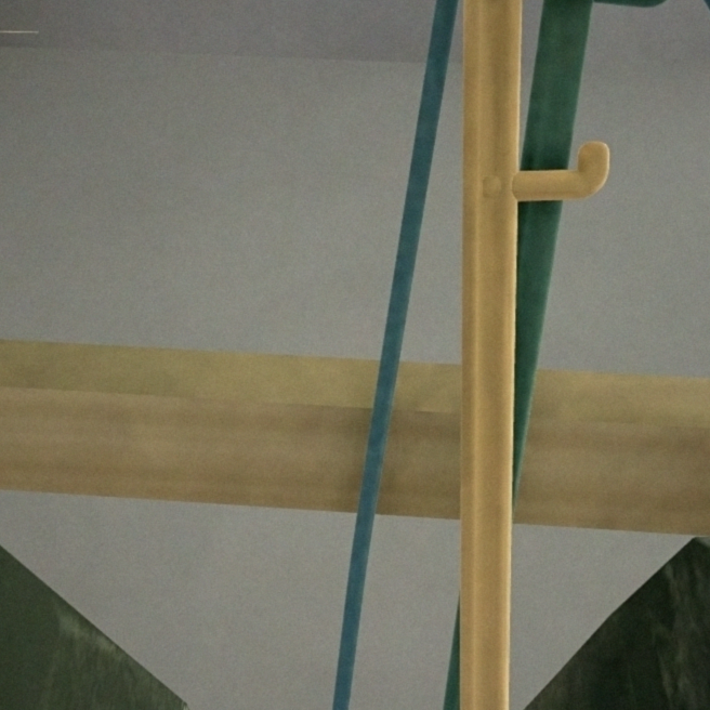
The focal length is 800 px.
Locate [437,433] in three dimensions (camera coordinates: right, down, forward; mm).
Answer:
(20, 19, 189)

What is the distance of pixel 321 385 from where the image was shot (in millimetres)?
192

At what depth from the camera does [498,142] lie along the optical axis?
12.5 cm

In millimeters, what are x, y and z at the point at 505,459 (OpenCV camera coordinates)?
(25, 18, 135)

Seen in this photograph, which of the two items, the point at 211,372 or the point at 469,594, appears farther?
the point at 211,372

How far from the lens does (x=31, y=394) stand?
0.192m

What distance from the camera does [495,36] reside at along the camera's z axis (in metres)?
0.123

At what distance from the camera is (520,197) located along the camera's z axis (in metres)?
0.127

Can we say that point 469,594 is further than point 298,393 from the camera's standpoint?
No

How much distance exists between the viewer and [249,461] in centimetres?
20.0

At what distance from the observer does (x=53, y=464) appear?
0.677 feet

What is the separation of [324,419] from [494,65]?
9.3cm

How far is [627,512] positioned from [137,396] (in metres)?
0.123

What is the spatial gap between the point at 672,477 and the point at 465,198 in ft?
0.335

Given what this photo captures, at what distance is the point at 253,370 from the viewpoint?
19.7cm

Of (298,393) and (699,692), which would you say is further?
(298,393)

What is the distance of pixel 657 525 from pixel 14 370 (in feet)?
0.539
